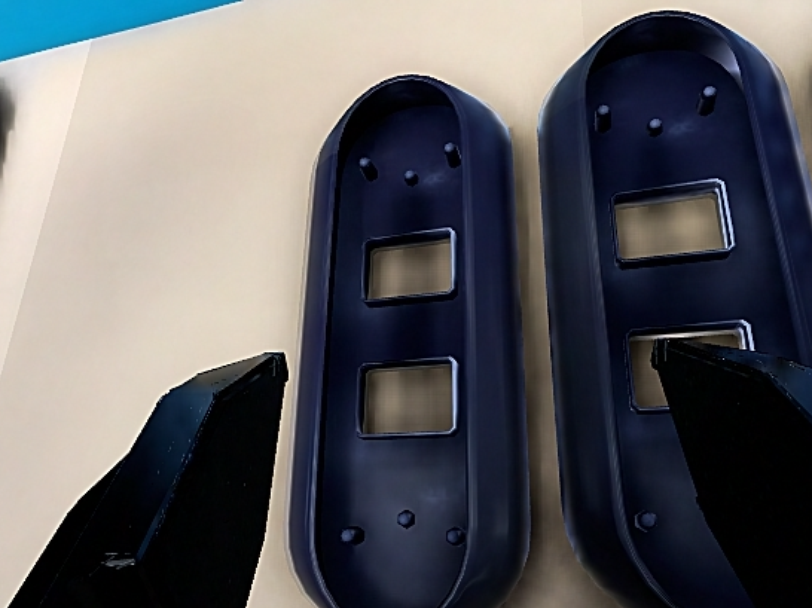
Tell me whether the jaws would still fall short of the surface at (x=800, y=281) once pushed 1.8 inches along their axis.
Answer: No
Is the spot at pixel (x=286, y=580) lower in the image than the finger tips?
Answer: Yes
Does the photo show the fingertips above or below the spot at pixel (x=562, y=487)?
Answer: Above
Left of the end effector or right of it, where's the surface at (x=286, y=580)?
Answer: Left
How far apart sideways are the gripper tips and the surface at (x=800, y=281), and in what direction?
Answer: 7 centimeters right
